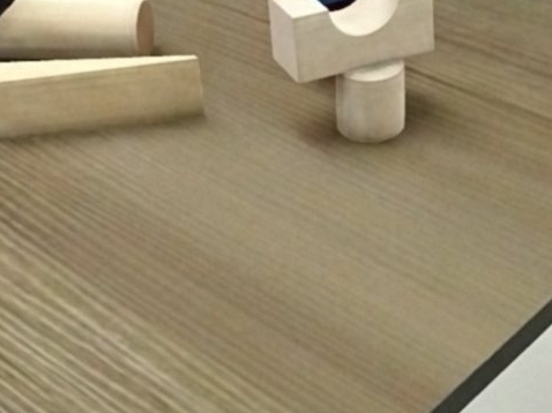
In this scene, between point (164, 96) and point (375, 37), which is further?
point (164, 96)

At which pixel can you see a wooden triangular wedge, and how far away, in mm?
[142,94], 538 mm

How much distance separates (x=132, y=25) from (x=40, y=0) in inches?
1.92

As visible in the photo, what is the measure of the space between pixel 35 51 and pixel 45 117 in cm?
6.4

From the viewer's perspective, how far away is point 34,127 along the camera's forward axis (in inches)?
21.25

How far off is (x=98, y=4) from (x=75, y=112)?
0.07 meters

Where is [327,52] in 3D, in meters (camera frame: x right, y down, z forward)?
(0.021, -0.062, 0.501)

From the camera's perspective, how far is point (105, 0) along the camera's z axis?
58.4 centimetres

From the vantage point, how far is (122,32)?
0.58 meters

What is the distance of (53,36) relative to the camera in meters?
0.58

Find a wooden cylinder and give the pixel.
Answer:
[377,114]

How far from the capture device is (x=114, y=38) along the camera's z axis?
0.58m

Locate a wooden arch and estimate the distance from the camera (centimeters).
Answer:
[303, 49], 49.7 centimeters

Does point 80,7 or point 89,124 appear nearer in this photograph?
point 89,124

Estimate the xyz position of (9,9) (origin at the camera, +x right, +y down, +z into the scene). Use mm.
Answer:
(-125, -93, 587)

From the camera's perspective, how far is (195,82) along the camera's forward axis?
1.766 feet

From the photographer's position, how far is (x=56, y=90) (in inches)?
20.93

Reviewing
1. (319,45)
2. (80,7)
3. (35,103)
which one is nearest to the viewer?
(319,45)

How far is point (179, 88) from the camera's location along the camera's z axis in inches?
21.21

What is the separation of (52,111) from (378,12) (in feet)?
0.48
